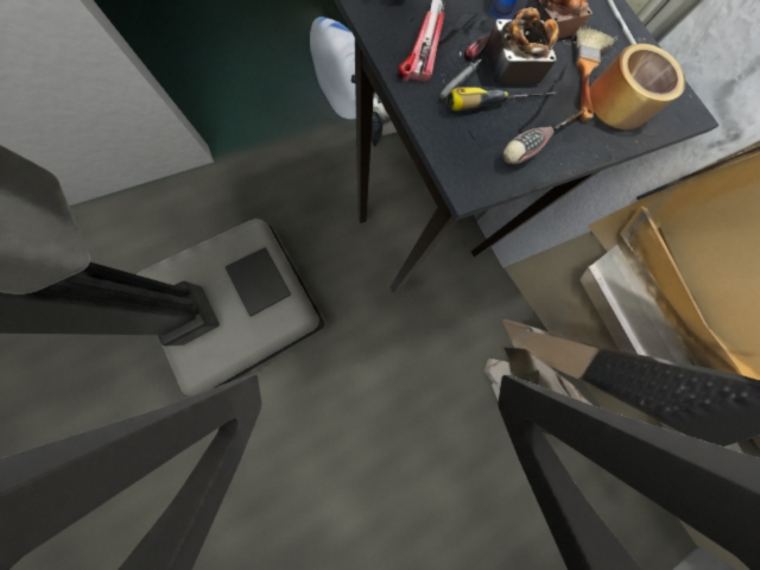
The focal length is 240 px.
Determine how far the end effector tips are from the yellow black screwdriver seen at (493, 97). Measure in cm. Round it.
The Euclidean distance from the gripper fingertips to the yellow black screwdriver seen at (493, 97) is 45 cm.
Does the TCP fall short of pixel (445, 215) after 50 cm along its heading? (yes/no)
No.
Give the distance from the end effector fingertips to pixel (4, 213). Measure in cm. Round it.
Pixel (4, 213) is located 44 cm from the end effector's fingertips.
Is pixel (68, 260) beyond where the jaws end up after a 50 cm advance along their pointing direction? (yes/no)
No.
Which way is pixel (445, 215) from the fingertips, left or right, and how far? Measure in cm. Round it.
To be in line with pixel (445, 215), the fingertips should slide 11 cm right.
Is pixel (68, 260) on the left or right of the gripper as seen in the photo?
Horizontally, pixel (68, 260) is offset from the gripper to the left.
